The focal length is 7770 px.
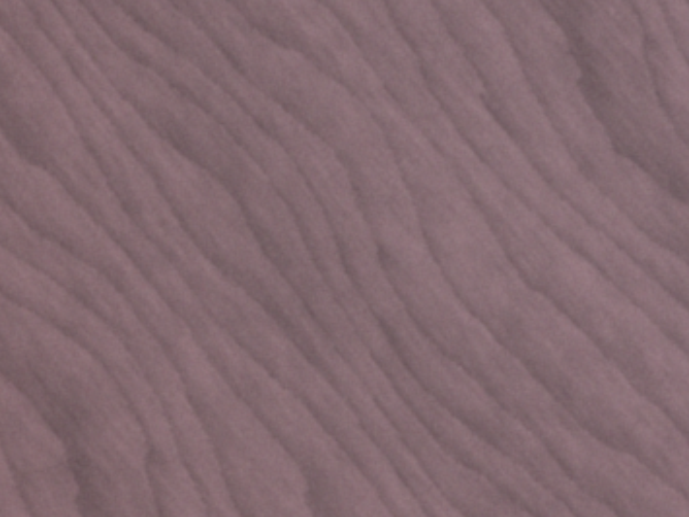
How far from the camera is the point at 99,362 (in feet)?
2.782

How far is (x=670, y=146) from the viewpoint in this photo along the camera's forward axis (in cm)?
87.2

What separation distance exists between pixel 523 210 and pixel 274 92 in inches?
1.24

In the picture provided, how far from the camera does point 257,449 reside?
0.843m

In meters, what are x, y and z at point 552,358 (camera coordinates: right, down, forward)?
(0.023, 0.011, 0.853)

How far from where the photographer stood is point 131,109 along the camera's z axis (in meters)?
0.869

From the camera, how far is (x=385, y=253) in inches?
33.86

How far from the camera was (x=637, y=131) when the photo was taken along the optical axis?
87.3cm

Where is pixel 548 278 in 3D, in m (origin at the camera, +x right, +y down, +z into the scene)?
(0.023, 0.002, 0.860)

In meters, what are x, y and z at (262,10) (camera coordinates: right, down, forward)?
(-0.009, -0.028, 0.879)

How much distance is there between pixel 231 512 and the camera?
2.748 feet

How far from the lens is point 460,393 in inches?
33.45

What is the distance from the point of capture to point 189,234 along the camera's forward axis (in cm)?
85.9

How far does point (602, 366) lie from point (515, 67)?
0.137 feet
